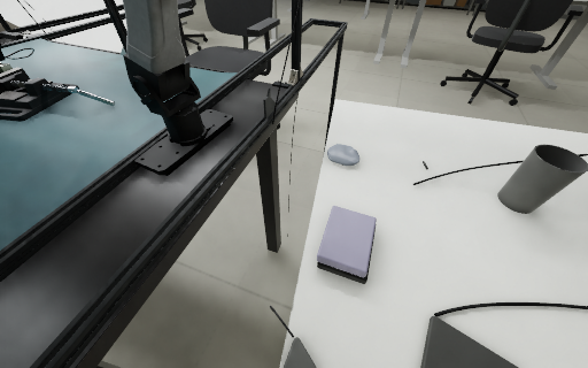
(1) Taking 60 centimeters as the threshold, is the box at (341, 250) beyond it from the camera?
Solution: nope
(2) Give the depth of the pen cup at (543, 166) relative to the camera. (Unit: cm)
Solution: 33.8 centimeters
(3) depth of pixel (85, 294)
(Unit: cm)
Solution: 28.0 centimeters
(4) Now find how far pixel (85, 294) is from the box at (341, 250). (Unit: cm)
Solution: 30.4 centimeters
(5) Measure the straight-line distance from pixel (33, 207) to the pen cup at (543, 166). (Unit: cm)
Solution: 73.0 centimeters
(6) Is the distance from the camera to pixel (300, 101) smaller than the distance from the camera to pixel (172, 306)?
Solution: nope
